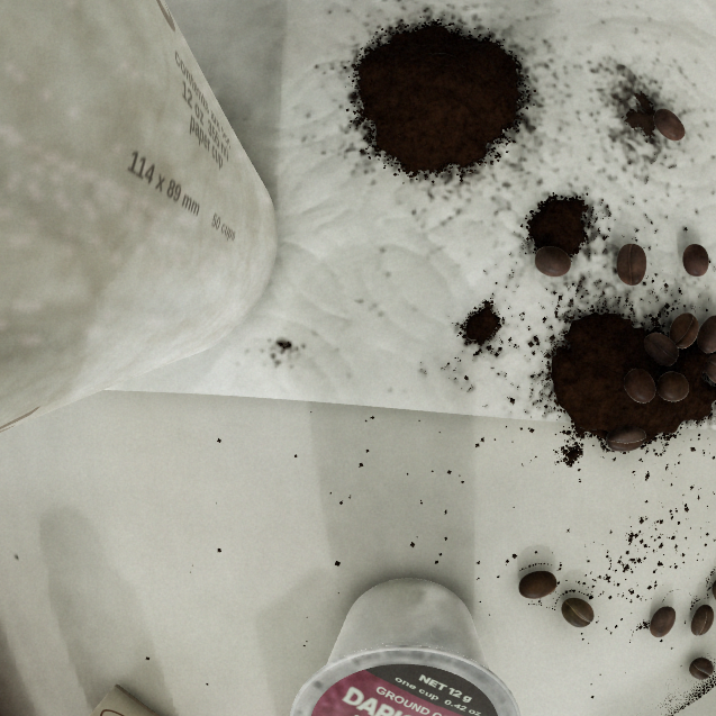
Looking at this photo, what's the depth of the point at 698,535 (centimetres)?
Answer:
About 12.1 centimetres
How far away from the viewer does the point at 592,435 sit (centimetres)?
Answer:
About 12.5 centimetres
Tell me how far into the scene the point at 671,417 sits, measured from the camera. Give it in centimetres.
Answer:
About 11.7 centimetres
